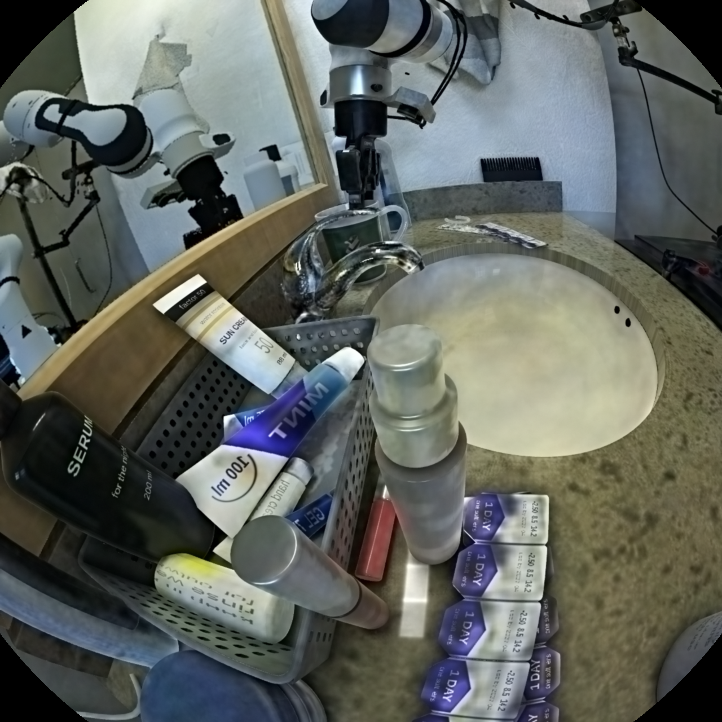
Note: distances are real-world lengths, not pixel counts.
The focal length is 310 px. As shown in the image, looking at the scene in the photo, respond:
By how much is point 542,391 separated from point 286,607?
1.294 feet

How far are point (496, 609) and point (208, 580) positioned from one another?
0.453ft

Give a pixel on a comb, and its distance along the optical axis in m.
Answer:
(533, 174), 0.555 m

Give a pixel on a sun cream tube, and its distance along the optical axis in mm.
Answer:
(260, 358), 227 mm

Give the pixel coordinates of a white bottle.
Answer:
(185, 576)

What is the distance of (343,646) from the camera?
0.107m

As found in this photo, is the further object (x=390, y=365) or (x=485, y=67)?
(x=485, y=67)

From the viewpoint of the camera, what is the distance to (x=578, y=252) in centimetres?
38.8

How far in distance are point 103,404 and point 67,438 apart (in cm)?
6.5

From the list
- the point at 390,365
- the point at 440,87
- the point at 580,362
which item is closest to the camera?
the point at 390,365

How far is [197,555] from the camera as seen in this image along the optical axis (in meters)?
0.146

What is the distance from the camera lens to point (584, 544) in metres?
0.115

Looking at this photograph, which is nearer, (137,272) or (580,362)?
(137,272)

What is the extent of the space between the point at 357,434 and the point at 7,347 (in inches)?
8.41

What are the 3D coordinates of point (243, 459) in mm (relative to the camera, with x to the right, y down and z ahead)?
(-73, 61, 177)

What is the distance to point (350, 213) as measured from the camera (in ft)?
0.939

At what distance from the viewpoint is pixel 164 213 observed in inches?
8.51

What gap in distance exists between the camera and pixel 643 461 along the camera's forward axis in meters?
0.135

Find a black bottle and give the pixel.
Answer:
(44, 468)

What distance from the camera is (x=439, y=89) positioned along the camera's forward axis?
1.316 feet

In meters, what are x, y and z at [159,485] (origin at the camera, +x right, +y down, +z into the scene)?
(-0.112, 0.069, 0.139)
